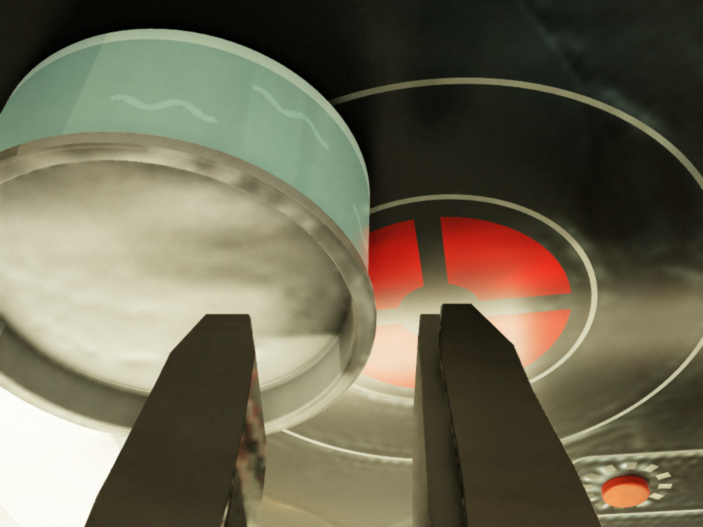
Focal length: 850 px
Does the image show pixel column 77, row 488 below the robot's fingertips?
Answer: Yes.
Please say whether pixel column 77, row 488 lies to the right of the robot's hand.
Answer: no
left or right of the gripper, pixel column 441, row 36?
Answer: Right, as far as I can tell.
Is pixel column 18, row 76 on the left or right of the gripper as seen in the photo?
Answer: Pretty sure it's left.
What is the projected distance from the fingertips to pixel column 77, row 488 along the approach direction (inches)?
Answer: Approximately 1.7 inches.
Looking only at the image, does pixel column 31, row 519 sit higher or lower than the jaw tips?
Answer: In the image, pixel column 31, row 519 appears lower than the jaw tips.
